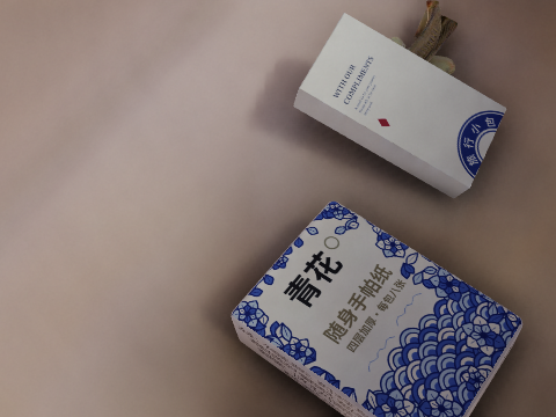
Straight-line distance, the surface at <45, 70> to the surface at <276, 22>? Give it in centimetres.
8.4
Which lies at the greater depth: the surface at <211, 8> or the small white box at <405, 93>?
surface at <211, 8>
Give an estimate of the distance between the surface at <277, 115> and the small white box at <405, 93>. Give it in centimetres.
4.6
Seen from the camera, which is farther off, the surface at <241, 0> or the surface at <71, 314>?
surface at <241, 0>
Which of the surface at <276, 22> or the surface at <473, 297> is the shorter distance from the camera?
surface at <473, 297>
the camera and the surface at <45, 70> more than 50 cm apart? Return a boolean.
false
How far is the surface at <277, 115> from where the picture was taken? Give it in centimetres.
22.9
